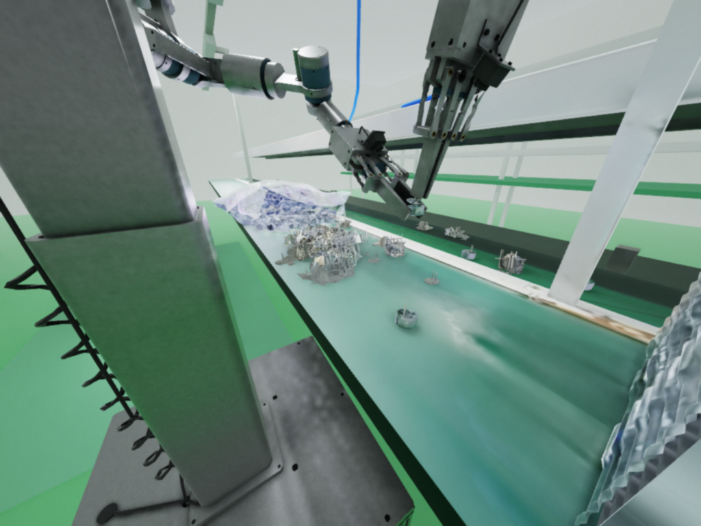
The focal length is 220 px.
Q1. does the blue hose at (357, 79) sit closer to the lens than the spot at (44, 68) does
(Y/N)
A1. N

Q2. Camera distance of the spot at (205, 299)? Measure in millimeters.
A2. 289 mm

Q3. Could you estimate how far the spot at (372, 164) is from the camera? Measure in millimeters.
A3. 367 mm

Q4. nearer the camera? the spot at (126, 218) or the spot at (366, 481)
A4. The spot at (126, 218)

